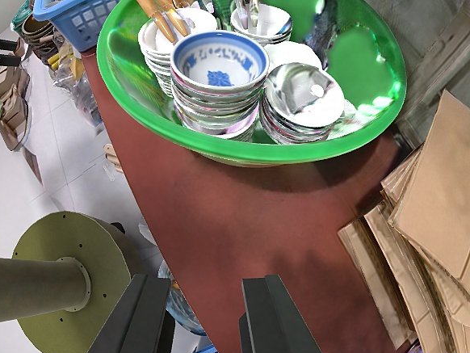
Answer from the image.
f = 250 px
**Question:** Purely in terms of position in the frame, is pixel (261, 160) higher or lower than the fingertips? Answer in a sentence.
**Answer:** In the frame, pixel (261, 160) appears higher than the fingertips.

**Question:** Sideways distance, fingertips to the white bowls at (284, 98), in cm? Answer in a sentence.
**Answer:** The left/right displacement of the white bowls at (284, 98) relative to the tool tip is 8.7 cm to the right.

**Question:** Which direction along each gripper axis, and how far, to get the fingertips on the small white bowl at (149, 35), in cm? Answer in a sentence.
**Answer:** Reaching the small white bowl at (149, 35) means the fingers travel 7.2 cm to the left, 17.0 cm up and 23.0 cm forward.

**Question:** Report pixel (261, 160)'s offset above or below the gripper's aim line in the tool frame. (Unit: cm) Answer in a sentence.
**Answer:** To line the gripper up with pixel (261, 160) in its own frame, it must move 3.3 cm up.

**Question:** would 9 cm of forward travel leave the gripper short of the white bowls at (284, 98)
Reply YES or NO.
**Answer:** YES

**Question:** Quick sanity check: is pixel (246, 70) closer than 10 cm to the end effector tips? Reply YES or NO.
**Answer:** NO

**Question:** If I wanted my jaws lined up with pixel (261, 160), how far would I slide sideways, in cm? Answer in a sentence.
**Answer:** The left/right displacement of pixel (261, 160) relative to the tool tip is 3.7 cm to the right.

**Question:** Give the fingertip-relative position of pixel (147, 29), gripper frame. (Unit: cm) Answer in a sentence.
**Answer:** I can touch pixel (147, 29) with my fingertips by moving 7.5 cm to the left, 17.8 cm up and 22.7 cm forward.

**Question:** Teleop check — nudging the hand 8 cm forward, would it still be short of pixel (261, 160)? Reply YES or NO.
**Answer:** YES

